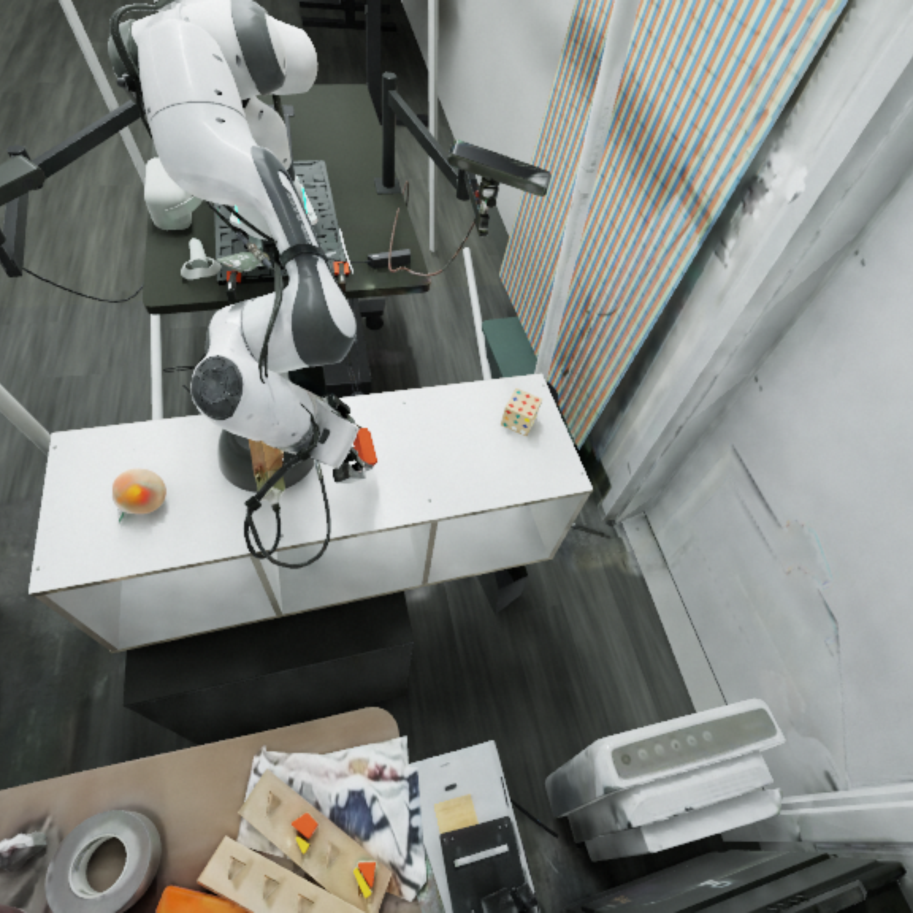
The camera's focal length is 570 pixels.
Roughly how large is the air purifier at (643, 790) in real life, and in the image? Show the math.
True size ≈ 52.1 cm
Edge pixels: (553, 815), (763, 759)
Size in the image = √((763 − 553)² + (815 − 759)²) = 217 px
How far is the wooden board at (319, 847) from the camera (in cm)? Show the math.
True size ≈ 22.2 cm
Edge pixels: (252, 791), (381, 899)
Size in the image = √((381 − 252)² + (899 − 791)²) = 168 px
Distance = focal length × true size ÷ size in the image = 570 × 22.2 ÷ 168 = 75.3 cm
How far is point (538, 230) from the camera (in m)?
1.984
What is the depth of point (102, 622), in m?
1.025
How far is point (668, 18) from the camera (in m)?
1.275
